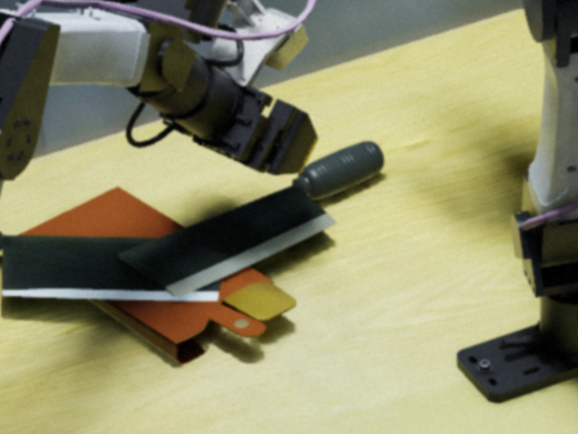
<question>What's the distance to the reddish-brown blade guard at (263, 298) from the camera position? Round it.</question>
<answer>roughly 4.2 meters</answer>
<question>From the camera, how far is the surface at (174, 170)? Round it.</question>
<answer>roughly 4.4 meters</answer>
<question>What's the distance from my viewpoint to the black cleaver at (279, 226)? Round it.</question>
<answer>roughly 4.3 meters</answer>
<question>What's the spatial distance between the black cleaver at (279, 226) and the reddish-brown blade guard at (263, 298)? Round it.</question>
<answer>roughly 0.1 meters</answer>
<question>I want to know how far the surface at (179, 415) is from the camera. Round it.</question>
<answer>roughly 4.1 meters</answer>
